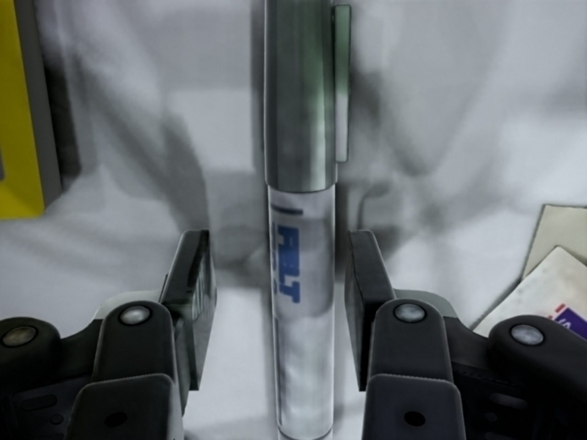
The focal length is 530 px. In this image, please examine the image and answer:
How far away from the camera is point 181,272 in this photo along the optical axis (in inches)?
4.49

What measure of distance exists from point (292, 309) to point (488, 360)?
0.187 ft

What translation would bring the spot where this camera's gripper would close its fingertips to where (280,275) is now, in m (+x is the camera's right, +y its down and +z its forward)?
(0.000, 0.003, -0.006)

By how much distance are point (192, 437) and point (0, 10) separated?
135mm

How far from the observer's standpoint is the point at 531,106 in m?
0.132

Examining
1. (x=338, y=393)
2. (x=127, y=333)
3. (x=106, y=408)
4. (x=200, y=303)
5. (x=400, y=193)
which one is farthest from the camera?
(x=338, y=393)

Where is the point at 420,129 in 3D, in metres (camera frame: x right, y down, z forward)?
(0.032, -0.023, 0.134)

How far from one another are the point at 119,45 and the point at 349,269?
3.05 inches

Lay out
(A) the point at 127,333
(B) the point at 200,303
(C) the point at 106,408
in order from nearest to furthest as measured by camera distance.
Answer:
(C) the point at 106,408 → (A) the point at 127,333 → (B) the point at 200,303

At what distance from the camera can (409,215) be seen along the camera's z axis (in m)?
0.144

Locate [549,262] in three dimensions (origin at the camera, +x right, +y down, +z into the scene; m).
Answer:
(0.070, 0.012, 0.146)

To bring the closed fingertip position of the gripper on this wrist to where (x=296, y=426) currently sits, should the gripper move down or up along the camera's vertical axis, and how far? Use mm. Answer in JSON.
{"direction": "down", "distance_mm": 48}

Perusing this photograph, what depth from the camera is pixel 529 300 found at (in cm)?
14.9

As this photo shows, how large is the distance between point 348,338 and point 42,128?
3.97 inches

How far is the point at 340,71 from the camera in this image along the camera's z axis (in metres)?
0.117

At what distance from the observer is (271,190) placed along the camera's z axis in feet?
0.417

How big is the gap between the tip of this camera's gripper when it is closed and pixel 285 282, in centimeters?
0.8

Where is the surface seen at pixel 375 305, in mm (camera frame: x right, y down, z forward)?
(16, 16, 101)

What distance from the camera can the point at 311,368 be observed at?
14.2 cm

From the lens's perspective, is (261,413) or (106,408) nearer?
(106,408)

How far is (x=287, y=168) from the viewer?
121 millimetres

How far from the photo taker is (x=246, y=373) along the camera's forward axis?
164 mm

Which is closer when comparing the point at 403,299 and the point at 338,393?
the point at 403,299

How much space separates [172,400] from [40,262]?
0.097 m

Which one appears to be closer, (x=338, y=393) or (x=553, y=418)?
(x=553, y=418)

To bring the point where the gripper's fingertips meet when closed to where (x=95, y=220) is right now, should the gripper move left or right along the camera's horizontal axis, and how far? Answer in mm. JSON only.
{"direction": "left", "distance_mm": 51}
